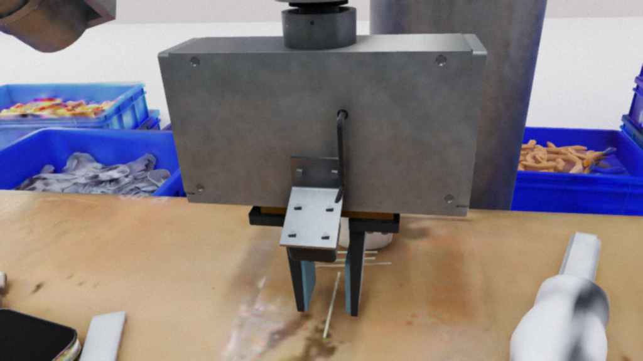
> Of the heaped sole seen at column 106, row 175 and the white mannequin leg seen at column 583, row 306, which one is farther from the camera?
The heaped sole
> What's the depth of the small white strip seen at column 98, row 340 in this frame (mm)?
279 mm
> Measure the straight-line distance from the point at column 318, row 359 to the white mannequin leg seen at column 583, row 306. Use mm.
148 mm
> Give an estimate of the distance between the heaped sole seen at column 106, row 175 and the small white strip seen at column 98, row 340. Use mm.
658 mm
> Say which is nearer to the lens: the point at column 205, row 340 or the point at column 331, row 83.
The point at column 331, row 83
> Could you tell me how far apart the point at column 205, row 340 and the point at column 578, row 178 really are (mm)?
1404 mm
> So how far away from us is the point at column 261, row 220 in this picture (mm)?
258 mm
